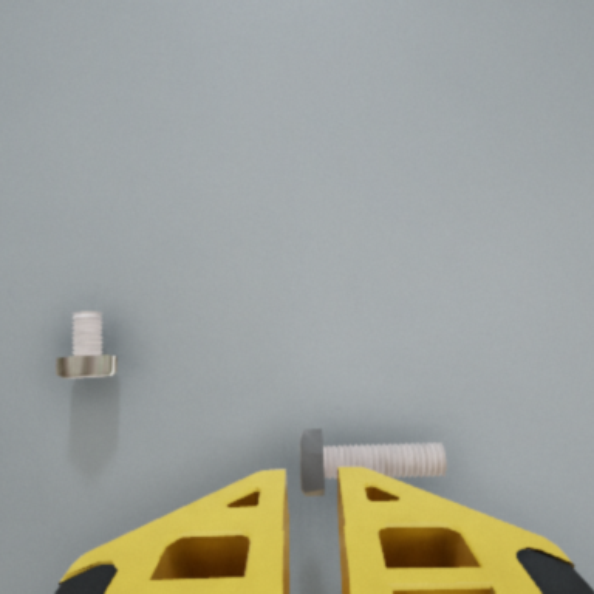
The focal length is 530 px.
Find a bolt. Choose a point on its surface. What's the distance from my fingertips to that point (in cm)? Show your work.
Where the fingertips would meet: at (312, 485), depth ≈ 9.3 cm
Bolt: at (402, 466), depth ≈ 9.1 cm
Forward = object depth - fingertip depth = 9.1 - 9.3 = -0.2 cm
Right of the fingertips ≈ 1.6 cm
Down from the fingertips ≈ -0.4 cm
Straight-line distance = √(forward² + right² + down²) = √((-0.2)² + 1.6² + (-0.4)²) = 1.7 cm
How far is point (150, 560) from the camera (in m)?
0.063
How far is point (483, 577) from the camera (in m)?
0.057
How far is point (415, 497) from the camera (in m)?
0.076
